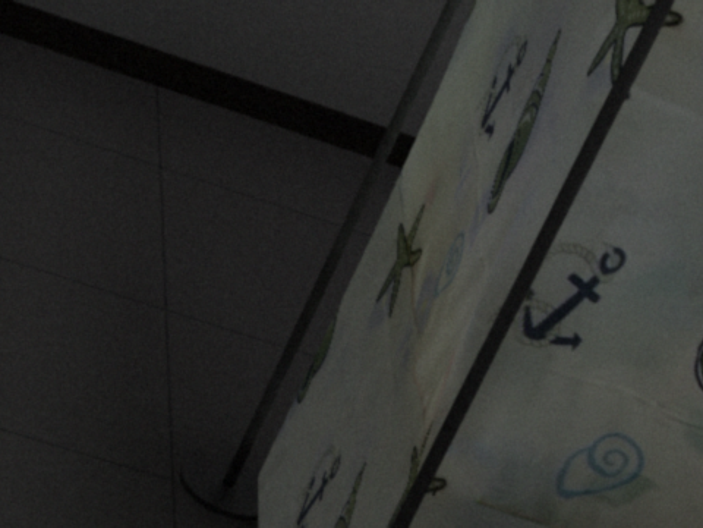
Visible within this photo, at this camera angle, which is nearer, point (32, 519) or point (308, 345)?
point (32, 519)

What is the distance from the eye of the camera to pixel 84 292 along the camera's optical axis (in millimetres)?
5750

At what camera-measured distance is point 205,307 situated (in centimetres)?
589.5

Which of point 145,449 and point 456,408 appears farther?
point 145,449

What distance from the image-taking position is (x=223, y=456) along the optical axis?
5.42 meters

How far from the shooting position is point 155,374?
559.4cm

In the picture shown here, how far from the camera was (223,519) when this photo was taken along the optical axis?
5260mm

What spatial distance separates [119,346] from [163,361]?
0.294 feet

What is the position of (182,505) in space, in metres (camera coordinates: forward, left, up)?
(5.247, 0.301, -0.429)

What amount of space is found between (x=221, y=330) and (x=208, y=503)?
25.46 inches

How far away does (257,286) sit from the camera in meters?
6.05

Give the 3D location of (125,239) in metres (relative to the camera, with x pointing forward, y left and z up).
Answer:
(5.999, 0.461, 0.049)

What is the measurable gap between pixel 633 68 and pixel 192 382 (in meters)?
2.02

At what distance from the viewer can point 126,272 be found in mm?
5887

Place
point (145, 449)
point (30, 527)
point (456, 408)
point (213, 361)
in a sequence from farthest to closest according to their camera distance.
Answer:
point (213, 361) → point (145, 449) → point (30, 527) → point (456, 408)

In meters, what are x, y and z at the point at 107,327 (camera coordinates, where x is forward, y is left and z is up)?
(5.671, 0.469, -0.123)

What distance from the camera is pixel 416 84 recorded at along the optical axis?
4.96 m

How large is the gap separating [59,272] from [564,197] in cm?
209.8

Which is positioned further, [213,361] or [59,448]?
[213,361]

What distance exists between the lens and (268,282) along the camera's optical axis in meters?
6.09

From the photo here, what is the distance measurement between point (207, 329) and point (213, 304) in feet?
0.35

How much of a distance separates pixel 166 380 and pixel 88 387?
0.626 feet

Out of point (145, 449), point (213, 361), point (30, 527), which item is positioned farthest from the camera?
point (213, 361)
